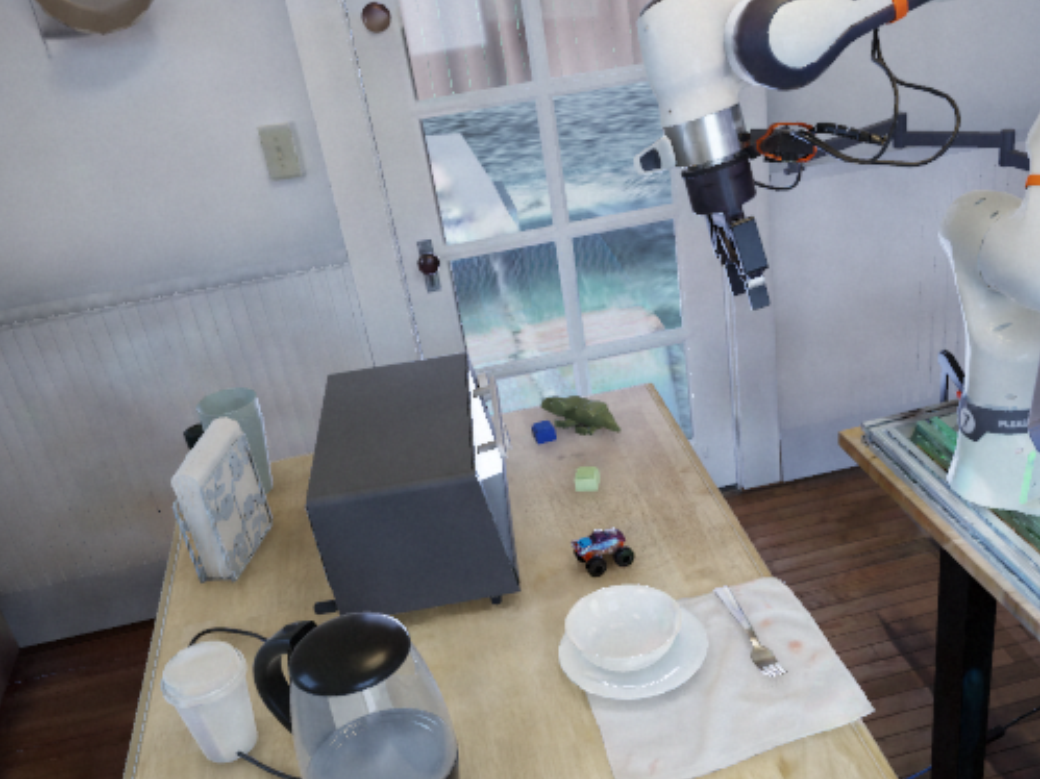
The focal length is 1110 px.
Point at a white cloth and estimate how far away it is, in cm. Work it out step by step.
Location: (784, 709)
Opposite edges: (596, 721), (825, 639)
Size in pixels = sqrt((825 - 596)^2 + (721 - 639)^2) = 243 px
True size: about 28.5 cm
Depth = focal length * true size / size in pixels = 1110 * 28.5 / 243 = 130.2 cm
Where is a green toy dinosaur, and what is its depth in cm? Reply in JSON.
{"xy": [590, 417], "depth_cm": 176.0}
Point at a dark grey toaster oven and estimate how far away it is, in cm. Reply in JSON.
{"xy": [419, 428], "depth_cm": 142.6}
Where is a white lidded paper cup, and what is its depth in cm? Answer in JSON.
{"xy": [226, 736], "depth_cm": 121.3}
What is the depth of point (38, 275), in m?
2.561
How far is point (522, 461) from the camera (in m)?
1.735
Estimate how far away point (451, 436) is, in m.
1.397
